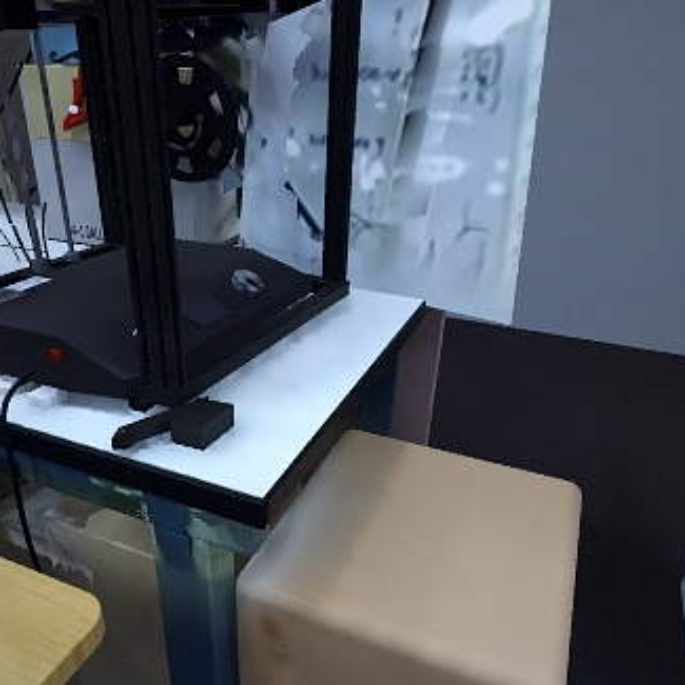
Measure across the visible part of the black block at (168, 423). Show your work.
Physical span ≈ 9.2 cm
Edges: (133, 423), (233, 423)
Span in pixels = 233 - 133 = 100 px
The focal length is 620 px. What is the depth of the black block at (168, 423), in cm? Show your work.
Distance from the camera = focal length × physical span / span in pixels = 620 × 9.2 / 100 = 57.0 cm
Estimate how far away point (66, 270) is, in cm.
76.7
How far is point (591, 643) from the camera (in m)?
1.38
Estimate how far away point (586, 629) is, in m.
1.42
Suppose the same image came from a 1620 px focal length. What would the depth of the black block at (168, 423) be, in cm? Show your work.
Distance from the camera = focal length × physical span / span in pixels = 1620 × 9.2 / 100 = 149.0 cm
